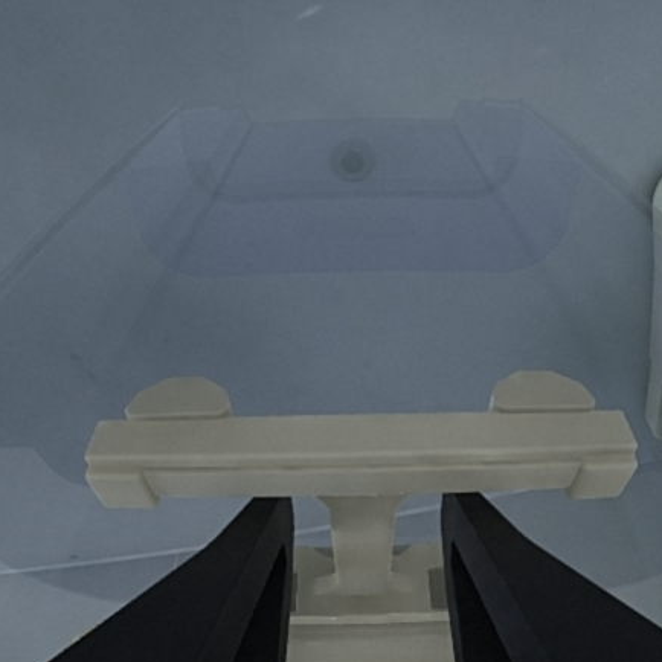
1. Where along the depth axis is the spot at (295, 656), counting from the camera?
4.8 inches
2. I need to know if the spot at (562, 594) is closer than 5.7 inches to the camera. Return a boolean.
true
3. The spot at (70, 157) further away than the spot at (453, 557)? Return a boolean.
true
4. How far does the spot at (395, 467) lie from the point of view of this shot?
3.1 inches
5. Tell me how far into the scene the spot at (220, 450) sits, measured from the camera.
3.2 inches
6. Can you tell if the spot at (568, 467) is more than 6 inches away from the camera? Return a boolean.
false
